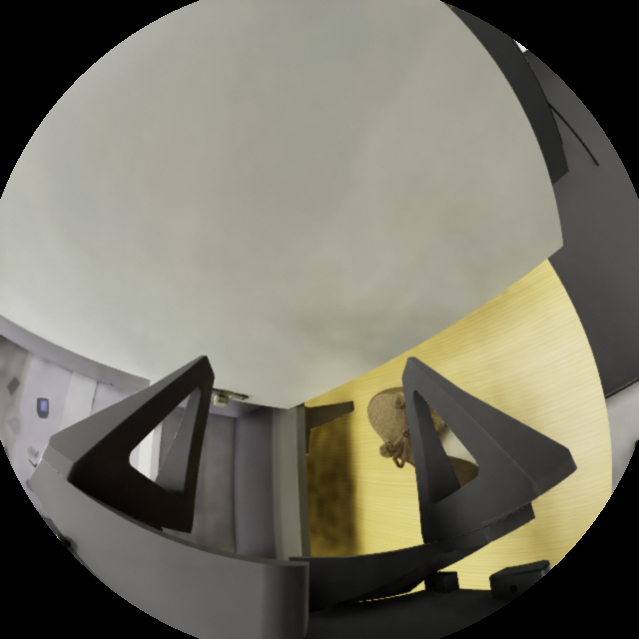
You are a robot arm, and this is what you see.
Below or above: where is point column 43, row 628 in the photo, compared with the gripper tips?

Below

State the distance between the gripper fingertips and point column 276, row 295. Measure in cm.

~4.5 centimeters

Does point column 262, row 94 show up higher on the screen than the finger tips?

Yes

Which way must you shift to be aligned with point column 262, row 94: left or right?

Left

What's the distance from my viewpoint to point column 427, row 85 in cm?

~4.3 centimeters

